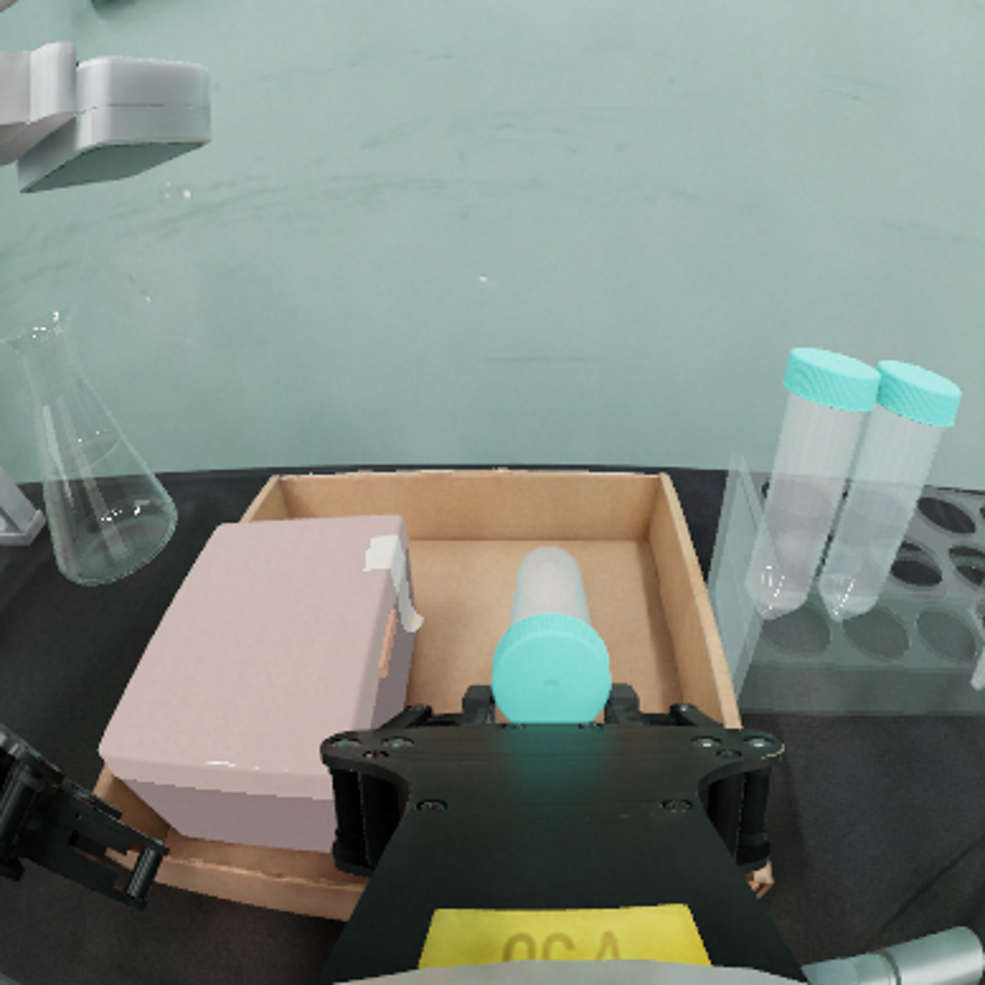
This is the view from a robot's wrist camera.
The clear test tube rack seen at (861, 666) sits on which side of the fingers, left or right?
right

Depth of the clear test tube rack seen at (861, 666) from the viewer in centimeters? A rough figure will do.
19

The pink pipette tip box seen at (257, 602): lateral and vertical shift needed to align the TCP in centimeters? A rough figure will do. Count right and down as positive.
(-10, -3)

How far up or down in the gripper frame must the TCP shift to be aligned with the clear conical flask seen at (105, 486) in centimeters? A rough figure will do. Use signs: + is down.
-9

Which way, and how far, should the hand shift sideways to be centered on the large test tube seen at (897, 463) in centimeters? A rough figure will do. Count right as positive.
13

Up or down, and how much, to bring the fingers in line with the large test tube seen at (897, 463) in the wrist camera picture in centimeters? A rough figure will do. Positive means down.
-8

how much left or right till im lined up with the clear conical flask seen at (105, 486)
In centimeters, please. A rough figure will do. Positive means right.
-24

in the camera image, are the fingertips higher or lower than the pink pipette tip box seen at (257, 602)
lower

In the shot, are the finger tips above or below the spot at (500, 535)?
below

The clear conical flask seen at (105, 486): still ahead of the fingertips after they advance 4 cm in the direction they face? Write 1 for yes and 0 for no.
1

